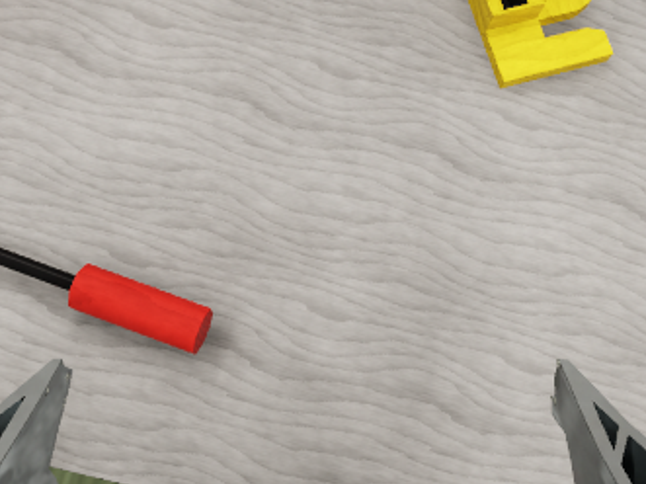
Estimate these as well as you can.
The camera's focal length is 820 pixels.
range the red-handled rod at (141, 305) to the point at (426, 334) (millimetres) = 88
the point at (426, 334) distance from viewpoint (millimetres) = 256
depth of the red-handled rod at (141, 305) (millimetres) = 239
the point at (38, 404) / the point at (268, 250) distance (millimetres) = 146
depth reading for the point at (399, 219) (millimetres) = 265
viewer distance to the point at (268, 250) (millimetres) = 260
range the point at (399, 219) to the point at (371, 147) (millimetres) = 26
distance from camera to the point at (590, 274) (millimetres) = 263
